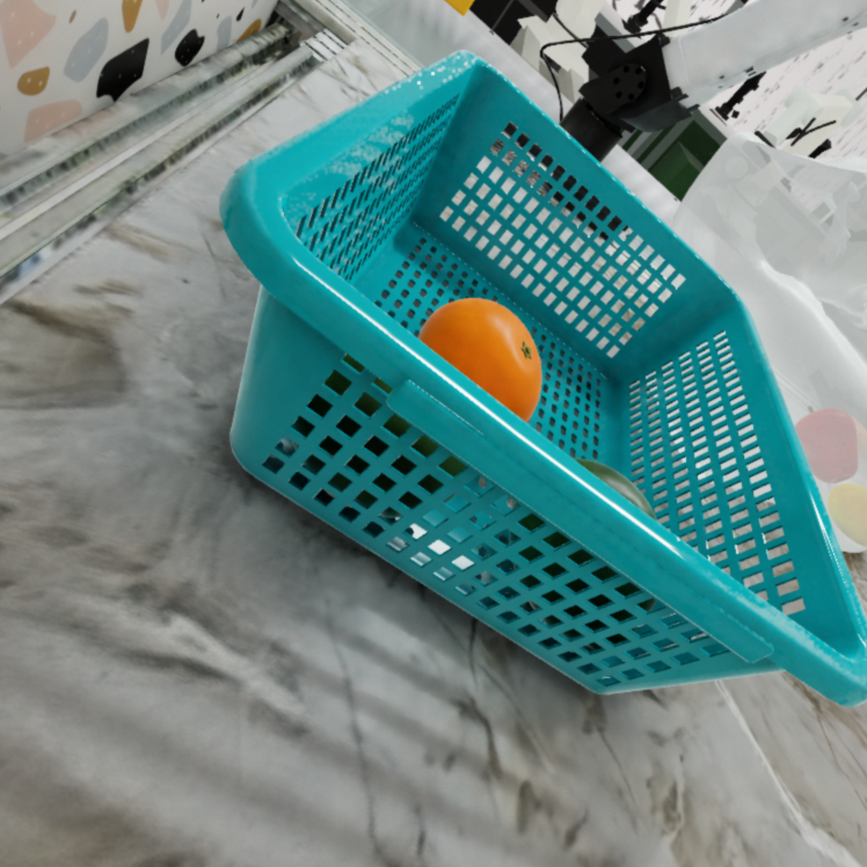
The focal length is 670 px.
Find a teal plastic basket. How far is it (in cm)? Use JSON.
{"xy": [406, 158], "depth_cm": 33.4}
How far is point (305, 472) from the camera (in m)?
0.228
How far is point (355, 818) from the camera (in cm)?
19.6
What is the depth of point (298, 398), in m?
0.202
